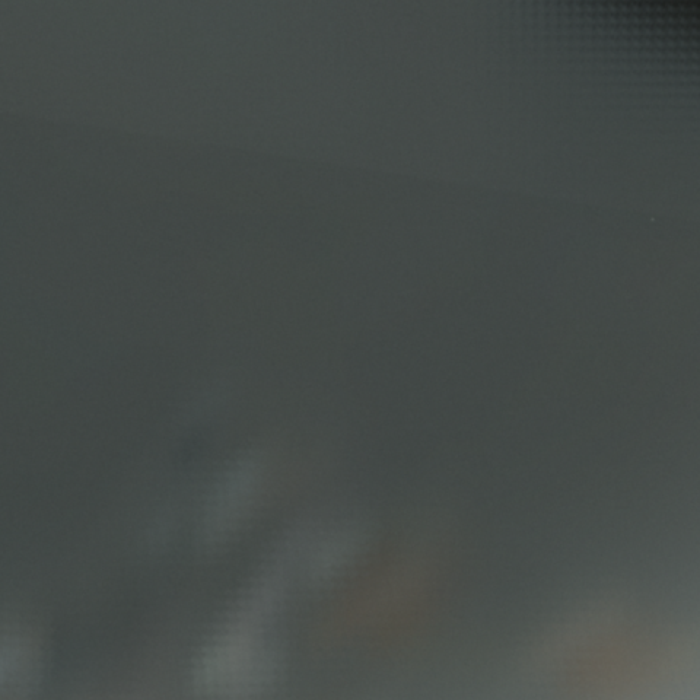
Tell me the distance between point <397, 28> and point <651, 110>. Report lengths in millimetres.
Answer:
252 mm.
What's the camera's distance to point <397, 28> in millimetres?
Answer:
747 mm.
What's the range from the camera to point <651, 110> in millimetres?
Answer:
840 mm.
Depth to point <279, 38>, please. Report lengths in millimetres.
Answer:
729 mm.
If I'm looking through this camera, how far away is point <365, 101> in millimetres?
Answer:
772 mm.
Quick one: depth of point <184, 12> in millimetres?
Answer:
702 mm.
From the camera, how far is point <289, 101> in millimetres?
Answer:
756 mm.
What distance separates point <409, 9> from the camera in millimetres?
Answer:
742 mm.
